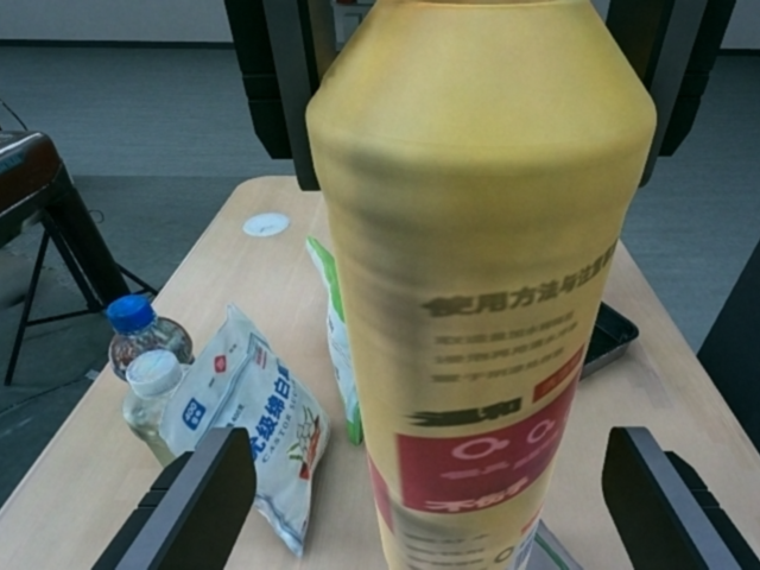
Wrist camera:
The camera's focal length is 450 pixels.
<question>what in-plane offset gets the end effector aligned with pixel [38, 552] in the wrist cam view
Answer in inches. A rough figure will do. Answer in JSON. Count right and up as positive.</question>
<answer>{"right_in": -12, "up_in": -10}</answer>
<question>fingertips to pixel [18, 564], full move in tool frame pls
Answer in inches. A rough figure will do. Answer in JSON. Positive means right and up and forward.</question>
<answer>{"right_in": -13, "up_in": -10, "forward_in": 6}</answer>
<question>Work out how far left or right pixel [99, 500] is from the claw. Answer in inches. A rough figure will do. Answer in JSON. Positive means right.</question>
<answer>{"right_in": -11}</answer>
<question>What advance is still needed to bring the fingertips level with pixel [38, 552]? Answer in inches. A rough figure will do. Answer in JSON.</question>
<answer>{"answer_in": 6}</answer>
